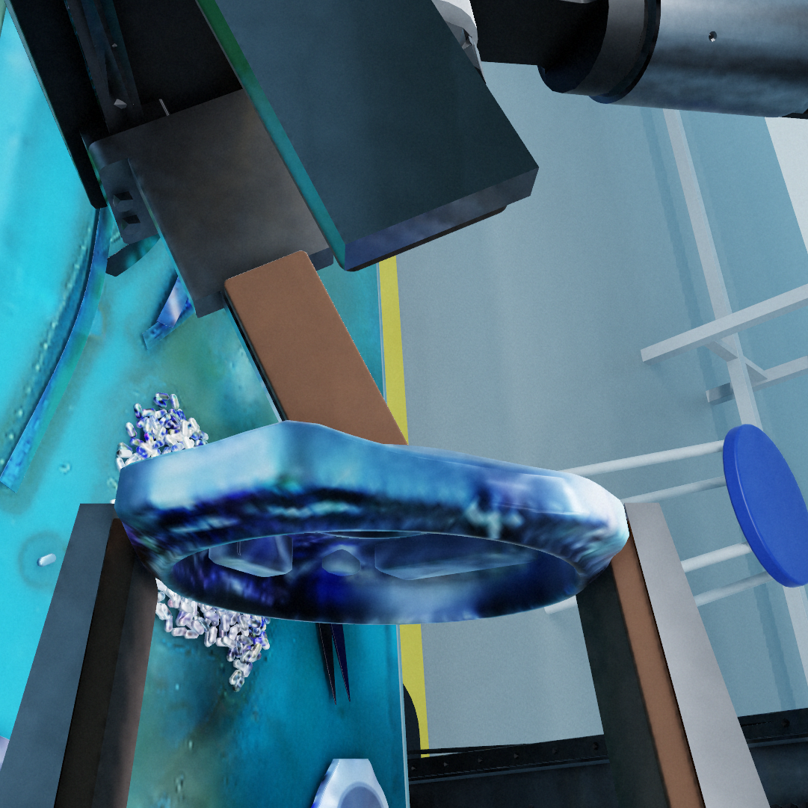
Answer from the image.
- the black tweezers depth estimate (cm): 47.9
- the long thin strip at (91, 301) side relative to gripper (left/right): left
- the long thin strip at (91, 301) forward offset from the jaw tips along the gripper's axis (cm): 28.2
